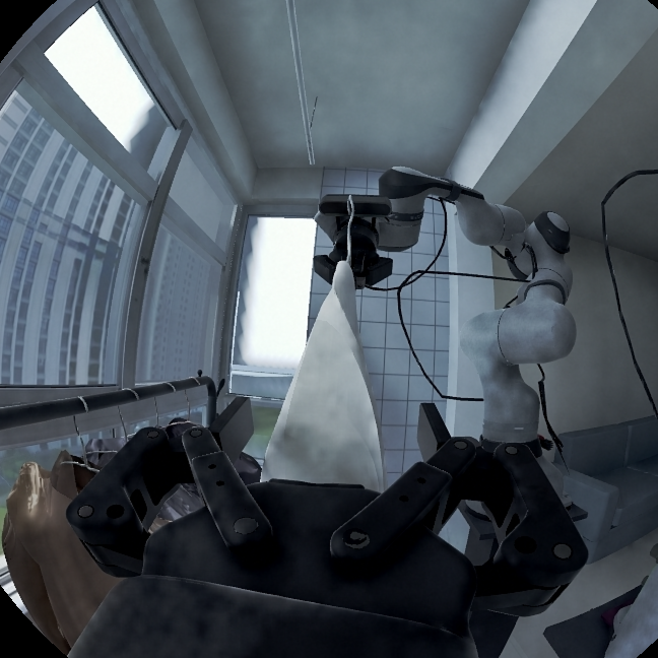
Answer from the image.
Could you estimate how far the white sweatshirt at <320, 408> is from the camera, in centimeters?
15.1 cm
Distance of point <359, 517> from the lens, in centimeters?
6.2 cm
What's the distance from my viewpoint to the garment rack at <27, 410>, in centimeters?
20.2 cm
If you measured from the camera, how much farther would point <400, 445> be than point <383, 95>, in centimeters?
45.3 cm
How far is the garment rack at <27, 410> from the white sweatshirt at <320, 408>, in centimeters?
32.9 cm
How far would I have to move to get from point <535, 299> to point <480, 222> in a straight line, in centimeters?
24.2 cm
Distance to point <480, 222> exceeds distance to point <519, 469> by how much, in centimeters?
52.1 cm
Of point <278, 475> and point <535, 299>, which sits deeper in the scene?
point <535, 299>
